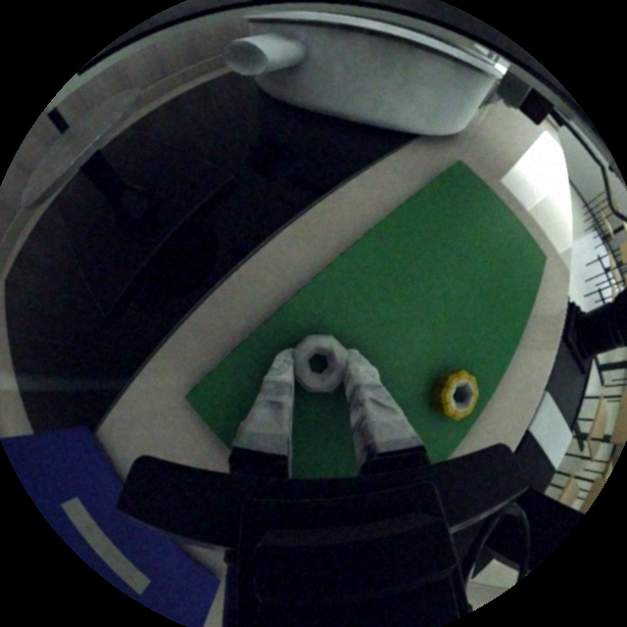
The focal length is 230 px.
| straight-line distance the yellow octagonal ring near column 464, row 396 to the white pot near column 277, row 57 | 28.3 centimeters. |
| the surface at column 168, row 106 distance from the white octagonal ring near column 318, row 382 | 41.1 centimeters. |
| distance camera to the surface at column 453, row 203 | 16.2 centimeters. |
| 3D dist the surface at column 491, row 425 to the black stand near column 134, row 209 | 32.8 centimeters. |
| line length the surface at column 453, row 203 to the surface at column 447, row 489 | 20.6 centimeters. |
| depth to the black stand near column 134, row 209 | 13.3 centimeters. |
| the white pot near column 277, row 57 camera range | 10.3 centimeters. |
